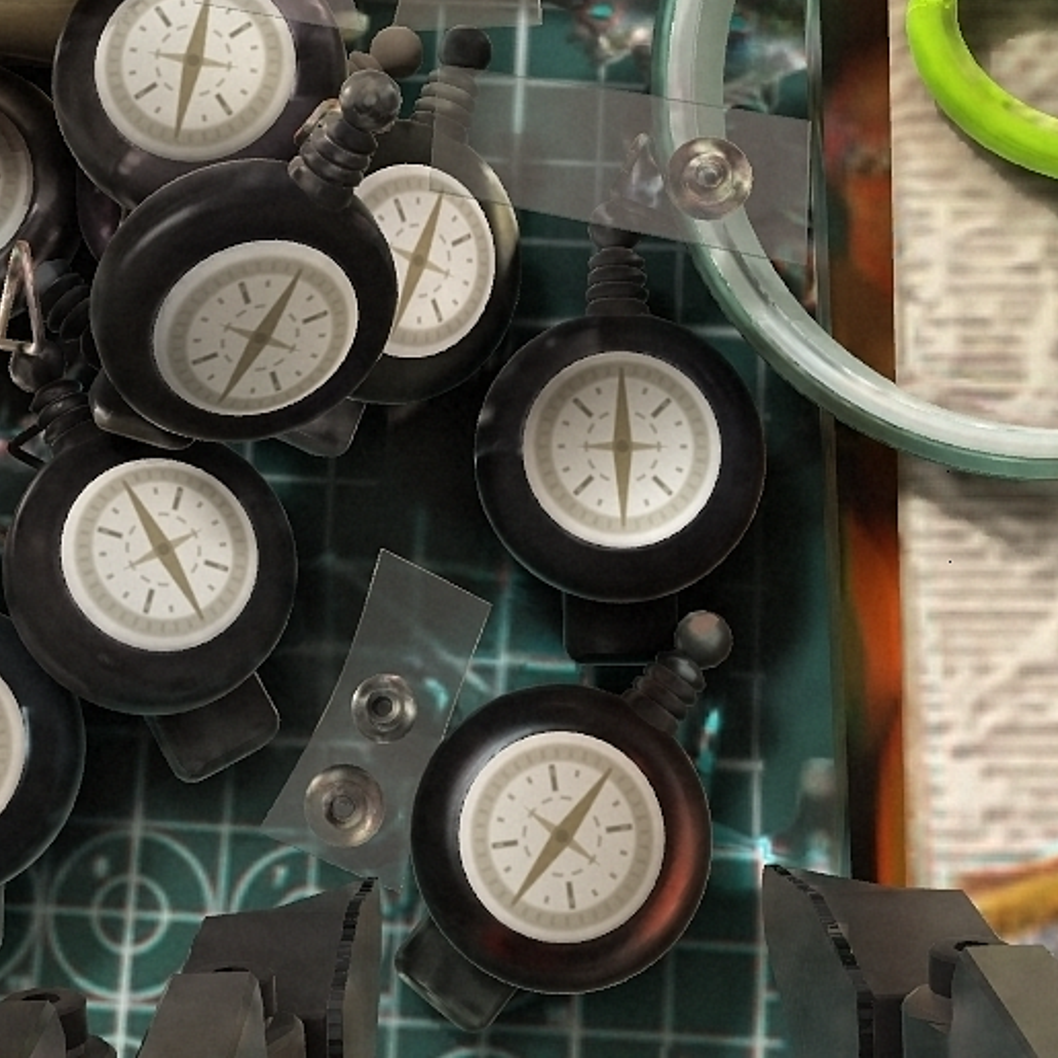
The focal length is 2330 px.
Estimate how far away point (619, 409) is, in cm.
25.7
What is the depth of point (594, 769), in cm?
24.9
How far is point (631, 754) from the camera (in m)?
0.25
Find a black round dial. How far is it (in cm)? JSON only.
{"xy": [561, 833], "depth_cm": 24.7}
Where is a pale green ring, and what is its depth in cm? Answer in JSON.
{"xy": [748, 298], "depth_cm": 25.2}
